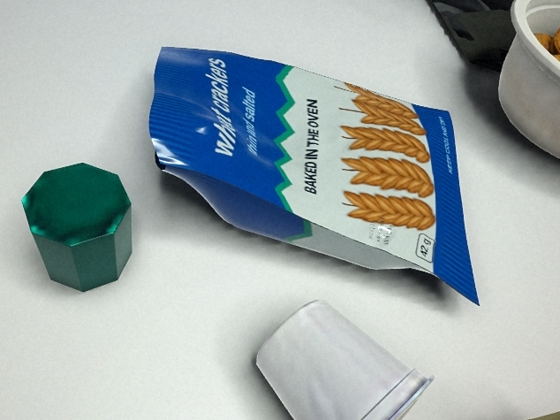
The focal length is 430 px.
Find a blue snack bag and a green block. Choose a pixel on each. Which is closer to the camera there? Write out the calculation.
Blue snack bag: at (313, 146), depth: about 21.7 cm
Green block: at (89, 246), depth: about 15.5 cm
Depths: 15.5 < 21.7
Answer: green block
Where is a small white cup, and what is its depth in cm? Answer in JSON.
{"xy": [316, 362], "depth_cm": 14.1}
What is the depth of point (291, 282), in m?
0.202
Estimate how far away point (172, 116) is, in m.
0.174
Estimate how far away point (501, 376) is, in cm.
19.1
